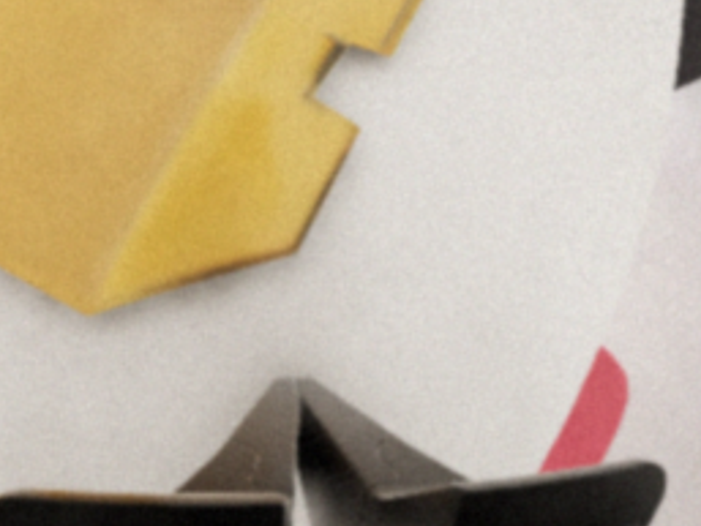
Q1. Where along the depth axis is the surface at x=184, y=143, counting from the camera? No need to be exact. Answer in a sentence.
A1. From where the picture was taken, the surface at x=184, y=143 is about 0.12 meters away.

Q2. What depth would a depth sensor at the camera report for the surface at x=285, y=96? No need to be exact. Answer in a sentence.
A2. The scene depth at the surface at x=285, y=96 is 0.12 meters.

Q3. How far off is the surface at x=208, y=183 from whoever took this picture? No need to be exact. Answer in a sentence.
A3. The distance from the camera to the surface at x=208, y=183 comes out to 0.12 meters.

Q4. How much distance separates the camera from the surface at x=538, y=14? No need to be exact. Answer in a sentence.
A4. Relative to the camera, the surface at x=538, y=14 sits at a depth of 0.15 meters.

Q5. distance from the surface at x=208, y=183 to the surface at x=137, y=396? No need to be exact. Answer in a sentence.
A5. The real-world distance between the surface at x=208, y=183 and the surface at x=137, y=396 is approximately 0.06 meters.

